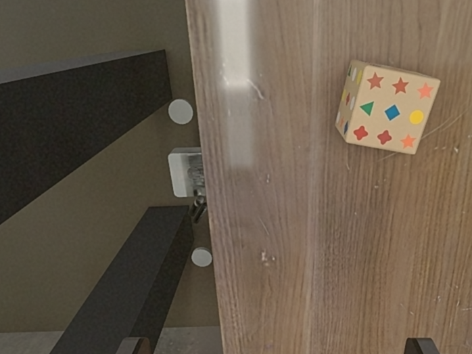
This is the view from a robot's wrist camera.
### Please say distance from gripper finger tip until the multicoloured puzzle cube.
8.4 inches

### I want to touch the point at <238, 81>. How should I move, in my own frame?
left 1.3 inches, then up 2.5 inches, then forward 9.6 inches

